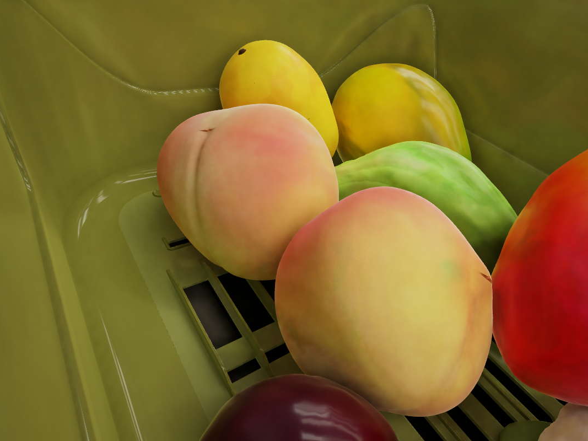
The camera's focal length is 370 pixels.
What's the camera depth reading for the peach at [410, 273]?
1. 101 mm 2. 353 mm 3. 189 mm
1.
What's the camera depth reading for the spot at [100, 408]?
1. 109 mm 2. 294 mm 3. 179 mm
1.
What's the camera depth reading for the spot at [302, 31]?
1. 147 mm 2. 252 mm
2.
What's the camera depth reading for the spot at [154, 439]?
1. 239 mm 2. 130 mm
2.
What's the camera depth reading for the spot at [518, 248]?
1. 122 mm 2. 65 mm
1.
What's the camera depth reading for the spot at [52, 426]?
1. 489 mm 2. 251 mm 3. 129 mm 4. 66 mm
4.
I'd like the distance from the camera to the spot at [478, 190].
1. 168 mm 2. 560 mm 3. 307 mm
1.
